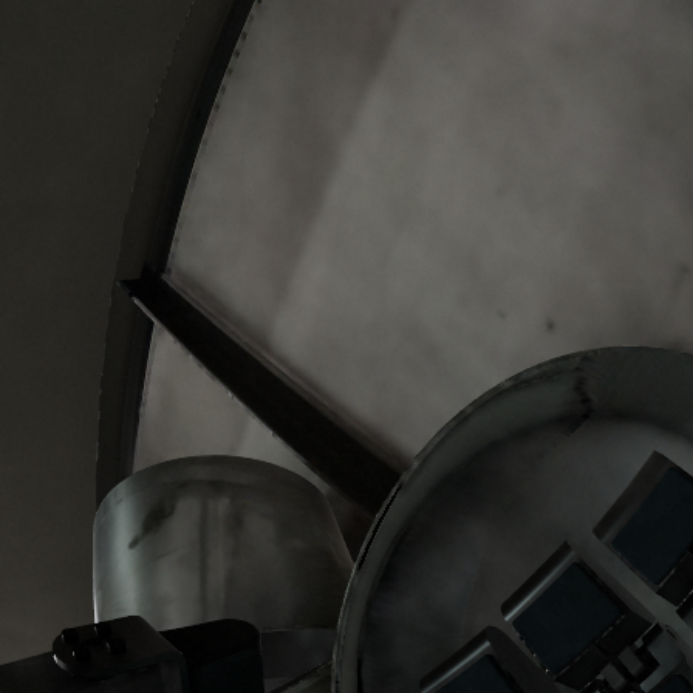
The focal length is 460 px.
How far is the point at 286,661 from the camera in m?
0.326

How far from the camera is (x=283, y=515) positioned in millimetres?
269

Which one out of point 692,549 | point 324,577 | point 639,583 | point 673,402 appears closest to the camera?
point 692,549

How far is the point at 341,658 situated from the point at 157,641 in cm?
6.4

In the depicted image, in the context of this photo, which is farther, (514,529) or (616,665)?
(514,529)

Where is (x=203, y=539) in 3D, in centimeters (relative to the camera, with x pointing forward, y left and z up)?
(23.4, 8.1, -10.7)

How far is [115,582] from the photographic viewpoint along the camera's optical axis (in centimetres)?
22.0

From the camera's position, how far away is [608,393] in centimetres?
19.9

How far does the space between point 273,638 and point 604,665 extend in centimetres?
34.9

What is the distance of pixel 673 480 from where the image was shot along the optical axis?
7.8 cm

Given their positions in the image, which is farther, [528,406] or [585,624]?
[528,406]

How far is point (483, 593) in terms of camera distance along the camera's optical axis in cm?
17.1

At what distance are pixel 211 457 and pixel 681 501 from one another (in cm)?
26.5

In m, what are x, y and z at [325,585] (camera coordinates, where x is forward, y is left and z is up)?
(0.240, 0.013, -0.137)

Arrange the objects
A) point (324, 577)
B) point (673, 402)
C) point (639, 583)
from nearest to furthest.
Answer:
point (639, 583) → point (673, 402) → point (324, 577)

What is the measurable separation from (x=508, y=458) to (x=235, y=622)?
150 millimetres

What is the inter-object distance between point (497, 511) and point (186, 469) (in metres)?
0.187

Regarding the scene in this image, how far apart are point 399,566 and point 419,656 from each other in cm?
4.1

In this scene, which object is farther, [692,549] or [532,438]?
[532,438]

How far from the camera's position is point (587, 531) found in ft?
0.590

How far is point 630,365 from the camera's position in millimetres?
180

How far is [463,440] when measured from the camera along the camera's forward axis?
0.607 ft

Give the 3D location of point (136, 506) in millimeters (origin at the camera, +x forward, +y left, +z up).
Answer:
(253, 130, -98)
